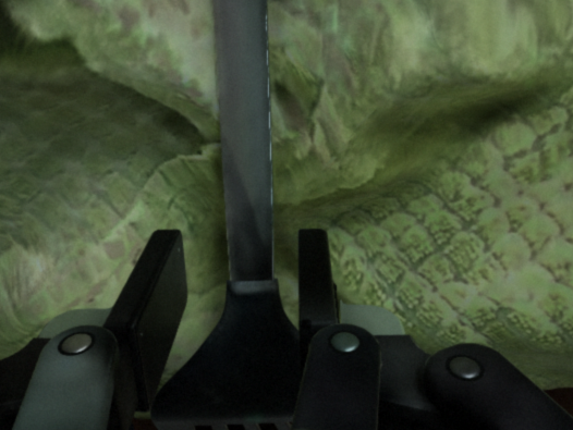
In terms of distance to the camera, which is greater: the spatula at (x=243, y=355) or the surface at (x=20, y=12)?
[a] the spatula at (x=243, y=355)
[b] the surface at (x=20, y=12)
a
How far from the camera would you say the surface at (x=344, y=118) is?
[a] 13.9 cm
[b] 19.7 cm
a
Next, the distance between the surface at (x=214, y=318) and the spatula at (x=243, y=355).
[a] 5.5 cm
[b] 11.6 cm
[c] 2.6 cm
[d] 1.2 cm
c
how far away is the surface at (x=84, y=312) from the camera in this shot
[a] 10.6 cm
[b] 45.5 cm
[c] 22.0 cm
a
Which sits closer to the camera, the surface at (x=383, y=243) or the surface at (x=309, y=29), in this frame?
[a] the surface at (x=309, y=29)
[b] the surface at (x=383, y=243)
a
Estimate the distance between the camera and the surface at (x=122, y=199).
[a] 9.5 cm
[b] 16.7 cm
b
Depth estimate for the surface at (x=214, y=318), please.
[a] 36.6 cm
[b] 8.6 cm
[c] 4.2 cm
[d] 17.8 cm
d
